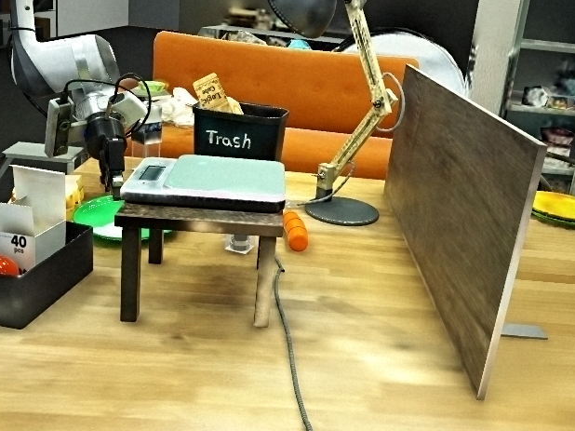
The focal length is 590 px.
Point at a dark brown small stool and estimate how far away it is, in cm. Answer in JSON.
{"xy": [157, 217], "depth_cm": 67.2}
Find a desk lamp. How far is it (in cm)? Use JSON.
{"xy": [296, 2], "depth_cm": 112.7}
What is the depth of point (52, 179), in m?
0.784
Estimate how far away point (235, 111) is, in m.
1.246
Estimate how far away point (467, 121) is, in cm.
79.2
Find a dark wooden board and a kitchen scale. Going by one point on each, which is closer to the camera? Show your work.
Dark wooden board: pixel (433, 196), depth ~ 91.5 cm
Kitchen scale: pixel (187, 178), depth ~ 73.6 cm
Depths: 73.6 < 91.5
Closer: kitchen scale
